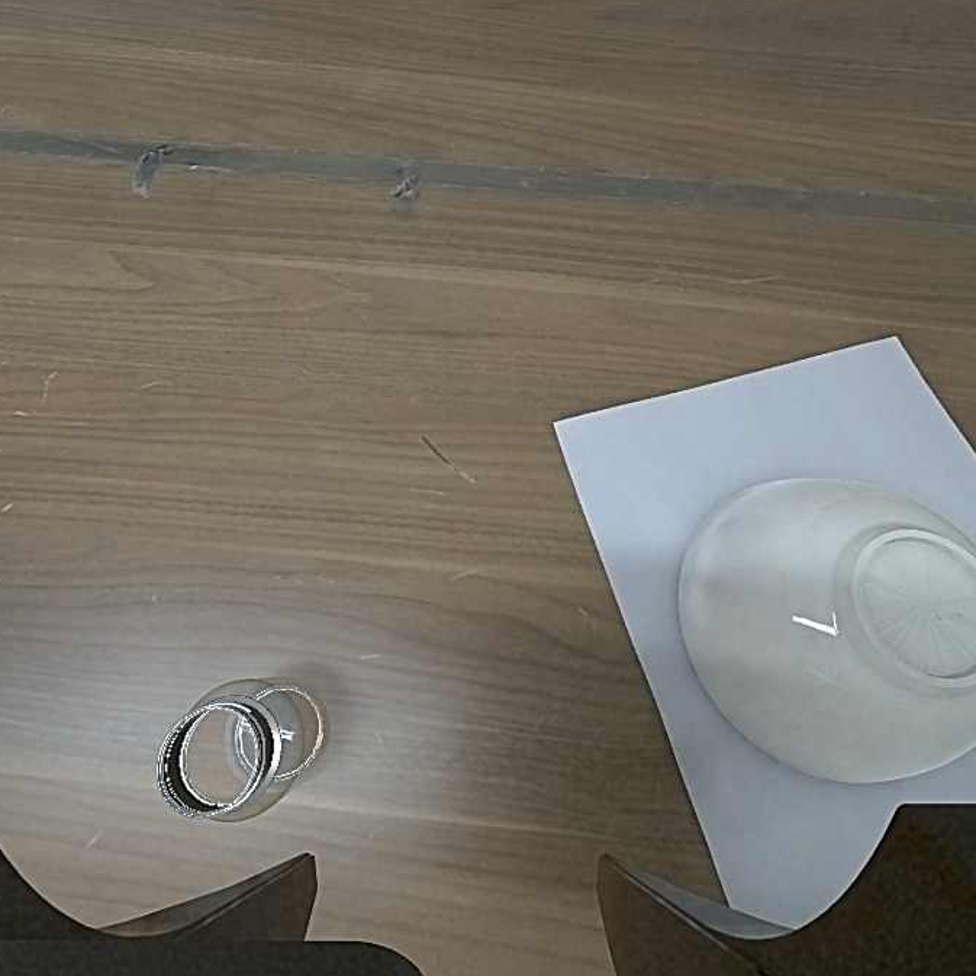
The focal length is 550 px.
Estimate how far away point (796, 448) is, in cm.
29.7
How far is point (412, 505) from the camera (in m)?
0.284
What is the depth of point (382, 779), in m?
0.241
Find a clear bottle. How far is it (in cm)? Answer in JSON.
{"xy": [264, 769], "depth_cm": 18.1}
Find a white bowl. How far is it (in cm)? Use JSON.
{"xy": [886, 615], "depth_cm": 20.7}
